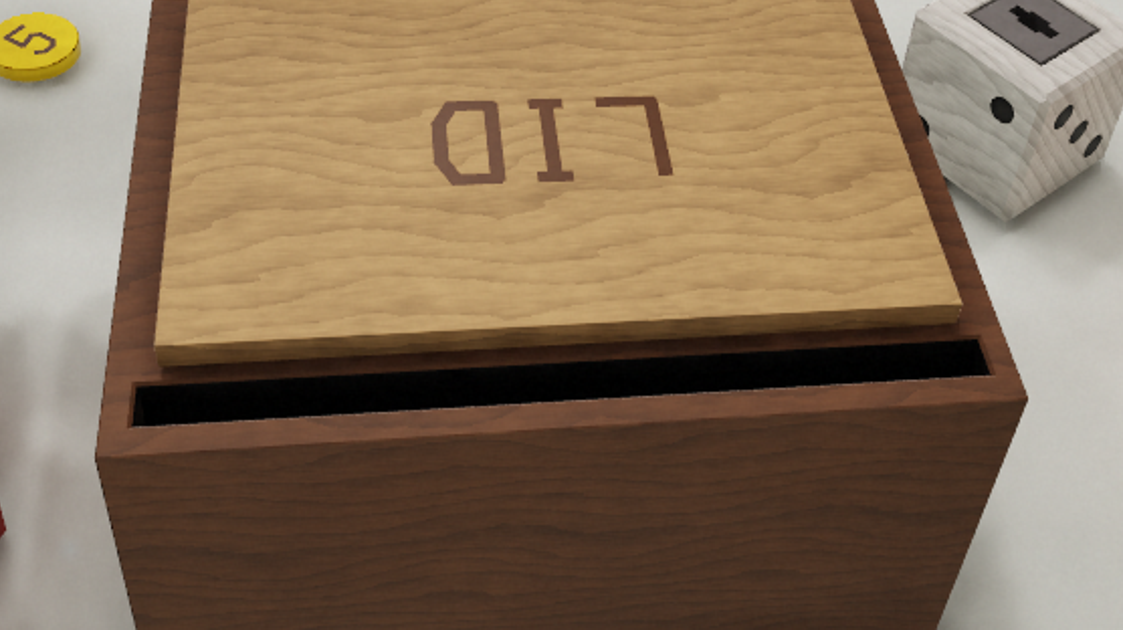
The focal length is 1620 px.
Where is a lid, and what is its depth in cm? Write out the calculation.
Pixel: (804, 192)
Edge pixels: (169, 182), (902, 142)
Size in the image = √((902 - 169)² + (182 - 142)²) = 734 px
Physical size ≈ 15.0 cm
Depth = focal length · physical size / size in the image = 1620 · 15.0 / 734 = 33.1 cm
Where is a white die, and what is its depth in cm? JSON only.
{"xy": [1037, 134], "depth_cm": 43.5}
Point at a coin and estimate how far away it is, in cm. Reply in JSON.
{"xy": [15, 37], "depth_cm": 46.7}
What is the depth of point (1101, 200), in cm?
47.2
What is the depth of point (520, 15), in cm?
36.3
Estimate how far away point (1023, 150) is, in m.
0.440
